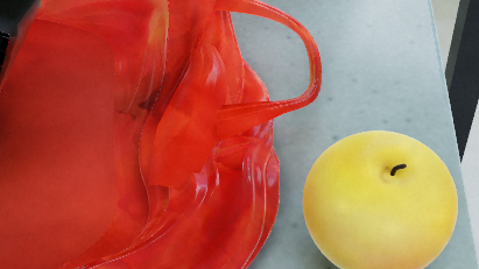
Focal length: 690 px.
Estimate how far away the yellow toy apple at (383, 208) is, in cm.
34.7
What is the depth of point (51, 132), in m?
0.443
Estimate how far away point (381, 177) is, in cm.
33.8
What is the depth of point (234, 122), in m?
0.399
